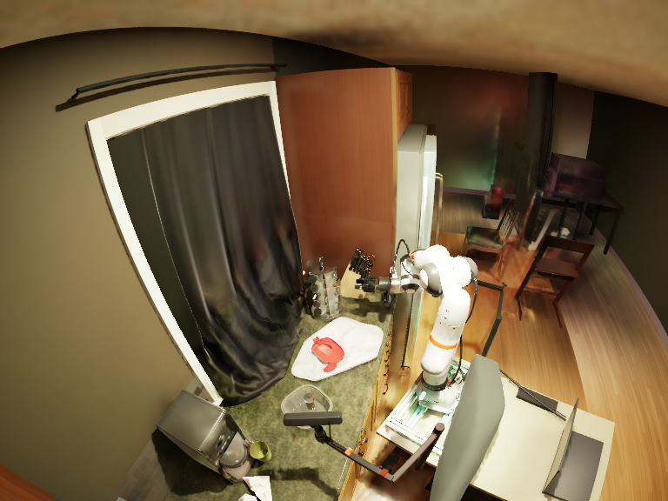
The scene depth at the laptop at (x=575, y=484) is 0.70 meters.
Of the black curtain at (x=191, y=199) and the coffee maker at (x=188, y=410), the shallower in depth is the coffee maker.
The distance from the camera to the quilted cloth at (x=363, y=350) is 1.43 meters.
Of the crumpled white paper towel at (x=257, y=486) and the red lid at (x=326, y=350), the more remote from the camera is the red lid.
When the spot at (x=421, y=205) and the spot at (x=30, y=341) are compared by distance to the camera, the closer is the spot at (x=30, y=341).
The camera's distance to the spot at (x=394, y=364) is greater than its distance to the spot at (x=170, y=35) by 1.56 meters.
Given the spot at (x=245, y=315) and the spot at (x=394, y=373), the farther one from the lens is the spot at (x=394, y=373).
The depth of the spot at (x=272, y=117) is 1.32 meters.
